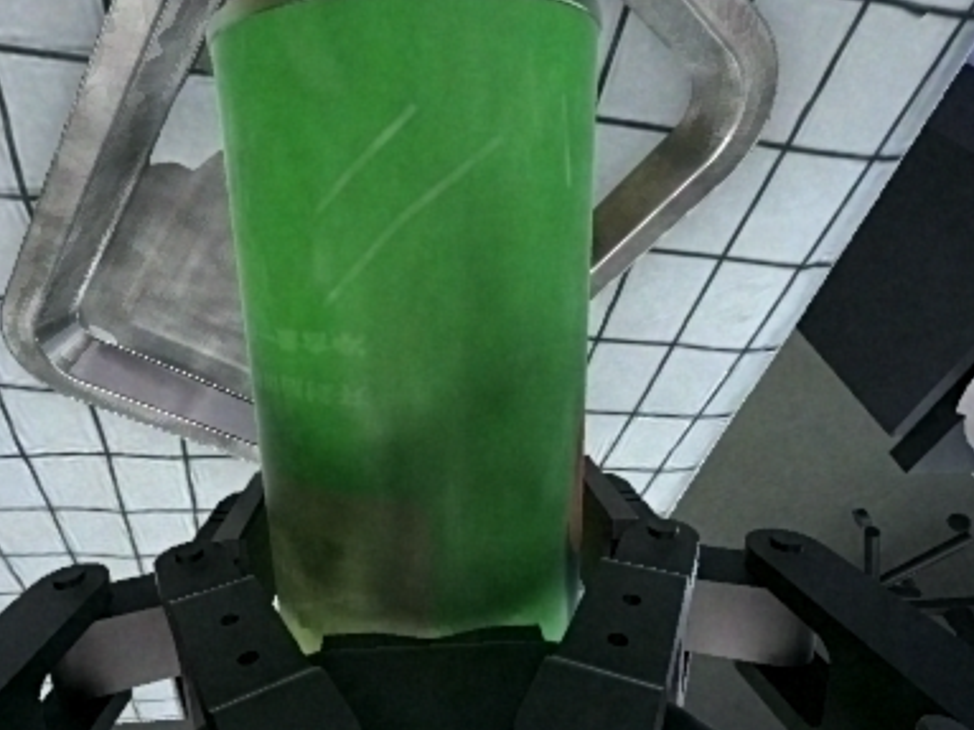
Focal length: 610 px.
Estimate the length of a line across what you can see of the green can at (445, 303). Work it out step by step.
Actual size ≈ 5.8 cm
Edge pixels: (244, 313), (589, 296)
Apparent size = sqrt((589 - 244)^2 + (313 - 296)^2) = 345 px
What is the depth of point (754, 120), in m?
0.198
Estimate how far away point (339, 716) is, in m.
0.061
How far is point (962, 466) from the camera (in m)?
0.360
